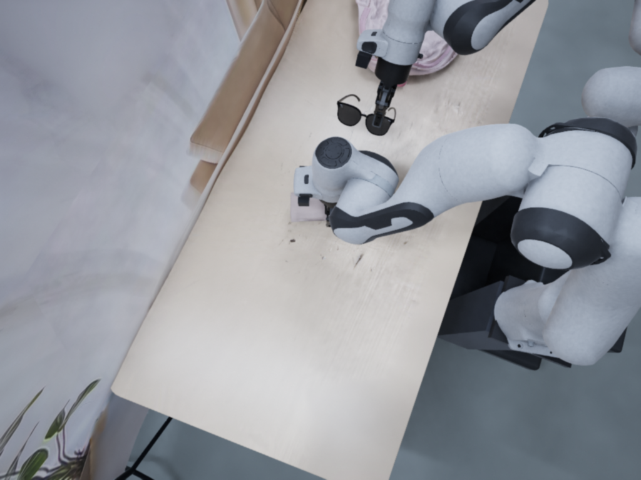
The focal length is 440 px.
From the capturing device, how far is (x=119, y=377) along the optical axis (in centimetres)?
113.1

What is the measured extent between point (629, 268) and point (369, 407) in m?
0.704

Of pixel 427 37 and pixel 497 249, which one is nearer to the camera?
pixel 427 37

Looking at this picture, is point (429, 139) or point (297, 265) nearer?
point (297, 265)

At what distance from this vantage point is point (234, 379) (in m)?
1.123

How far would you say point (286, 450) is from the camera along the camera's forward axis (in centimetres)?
108.1

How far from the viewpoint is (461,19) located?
2.666ft

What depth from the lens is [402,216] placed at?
2.371ft

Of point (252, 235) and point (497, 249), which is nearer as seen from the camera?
point (252, 235)

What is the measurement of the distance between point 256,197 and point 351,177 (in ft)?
1.425

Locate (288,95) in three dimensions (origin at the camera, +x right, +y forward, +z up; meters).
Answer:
(-0.096, 1.310, 0.429)

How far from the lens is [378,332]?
114.3 cm

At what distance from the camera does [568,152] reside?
563 millimetres

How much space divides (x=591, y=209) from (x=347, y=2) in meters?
1.135

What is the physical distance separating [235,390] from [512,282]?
0.764m

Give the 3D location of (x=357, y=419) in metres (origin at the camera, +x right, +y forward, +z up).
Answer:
(0.091, 1.095, -0.446)

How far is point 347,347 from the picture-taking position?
1.136m
